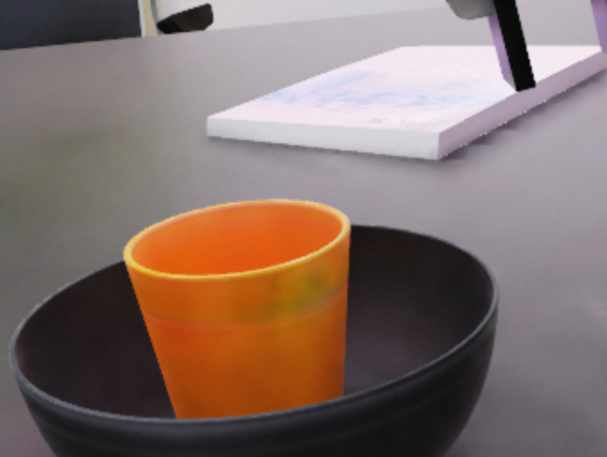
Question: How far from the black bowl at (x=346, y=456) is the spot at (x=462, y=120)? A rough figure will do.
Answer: Approximately 49cm.

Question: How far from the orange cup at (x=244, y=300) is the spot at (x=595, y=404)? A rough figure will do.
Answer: Approximately 16cm.

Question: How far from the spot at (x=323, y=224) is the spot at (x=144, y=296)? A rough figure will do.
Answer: Approximately 7cm.

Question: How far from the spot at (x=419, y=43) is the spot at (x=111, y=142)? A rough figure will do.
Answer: Approximately 39cm.

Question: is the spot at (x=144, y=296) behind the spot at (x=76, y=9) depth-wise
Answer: No.

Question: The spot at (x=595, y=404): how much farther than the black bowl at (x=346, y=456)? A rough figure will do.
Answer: 10cm behind.

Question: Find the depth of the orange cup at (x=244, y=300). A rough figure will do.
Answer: It's about 39cm away.

